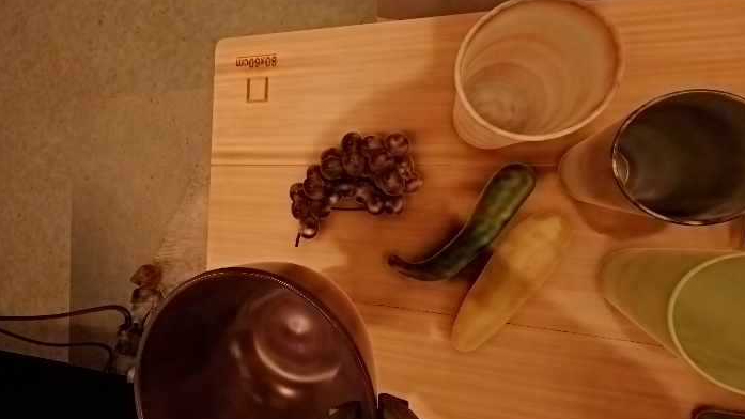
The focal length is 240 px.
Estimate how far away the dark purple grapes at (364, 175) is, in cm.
24.4
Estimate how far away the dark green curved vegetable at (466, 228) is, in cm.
20.9
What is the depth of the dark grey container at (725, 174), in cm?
14.0
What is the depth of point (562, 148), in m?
0.22
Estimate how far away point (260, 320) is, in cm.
19.8
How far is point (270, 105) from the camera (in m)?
0.29
